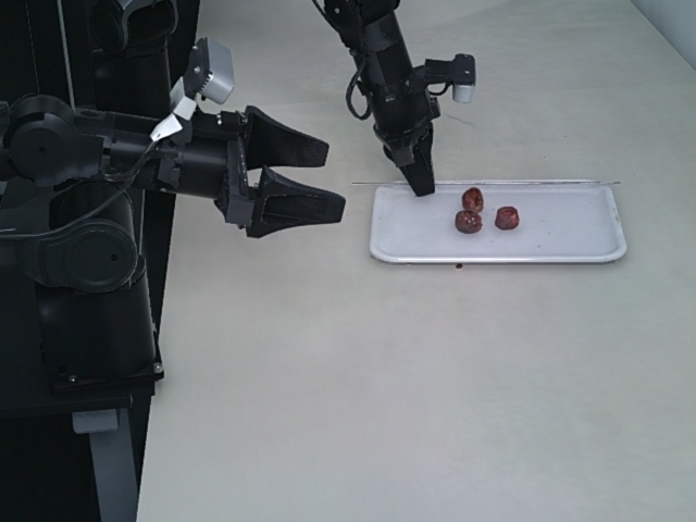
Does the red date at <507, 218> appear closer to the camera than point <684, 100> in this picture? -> yes
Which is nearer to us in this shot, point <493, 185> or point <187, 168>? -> point <187, 168>
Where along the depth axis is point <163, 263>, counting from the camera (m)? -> 3.04 m
